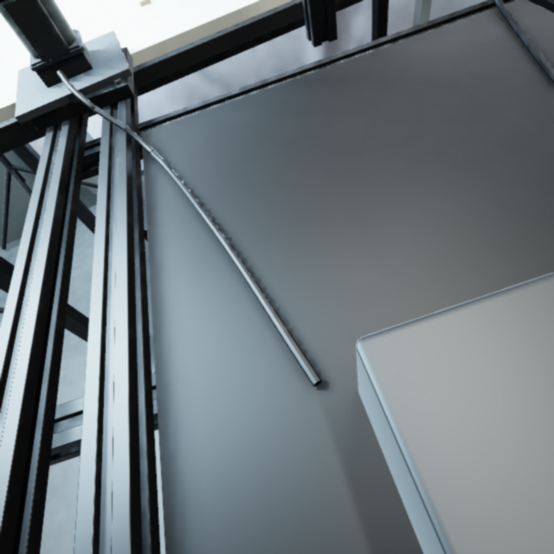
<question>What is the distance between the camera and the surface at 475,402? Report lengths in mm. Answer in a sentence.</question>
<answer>The surface at 475,402 has a depth from the camera of 131 millimetres.</answer>
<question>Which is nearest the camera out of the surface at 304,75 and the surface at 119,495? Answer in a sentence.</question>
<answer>Of the surface at 304,75 and the surface at 119,495, the camera is closer to the surface at 119,495.</answer>
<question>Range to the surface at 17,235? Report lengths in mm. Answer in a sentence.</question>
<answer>In camera coordinates, the surface at 17,235 has a depth of 1533 millimetres.</answer>
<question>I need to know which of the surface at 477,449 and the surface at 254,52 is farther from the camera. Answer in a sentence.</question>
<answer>Of the two, the surface at 477,449 and the surface at 254,52, the farther is the surface at 254,52.</answer>
